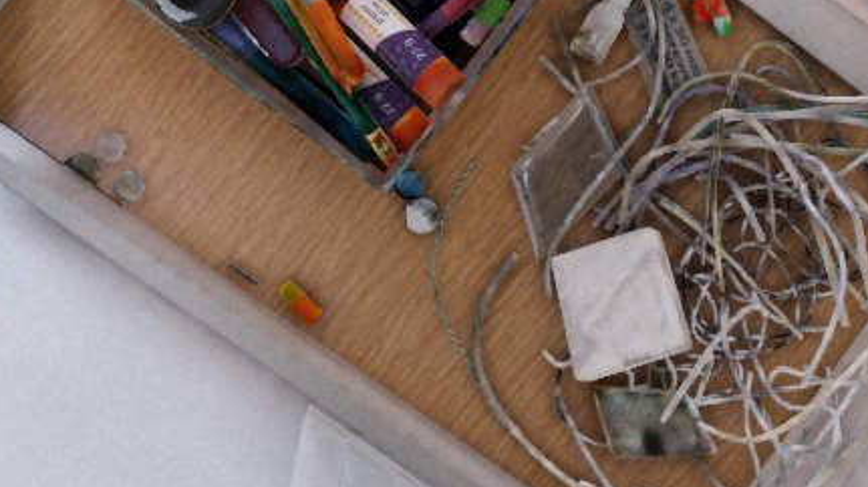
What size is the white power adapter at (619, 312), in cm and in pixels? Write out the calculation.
Physical span: about 7.6 cm
Edges: (599, 241), (635, 365)
Span in pixels = sqrt((635 - 599)^2 + (365 - 241)^2) = 129 px
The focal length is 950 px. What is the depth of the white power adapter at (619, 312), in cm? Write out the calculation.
Depth = focal length * physical span / span in pixels = 950 * 7.6 / 129 = 56.0 cm
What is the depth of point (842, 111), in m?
0.579
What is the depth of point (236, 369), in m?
0.503
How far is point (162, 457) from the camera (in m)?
0.358
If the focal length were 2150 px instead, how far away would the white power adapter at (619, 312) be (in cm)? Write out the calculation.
Depth = focal length * physical span / span in pixels = 2150 * 7.6 / 129 = 126.7 cm
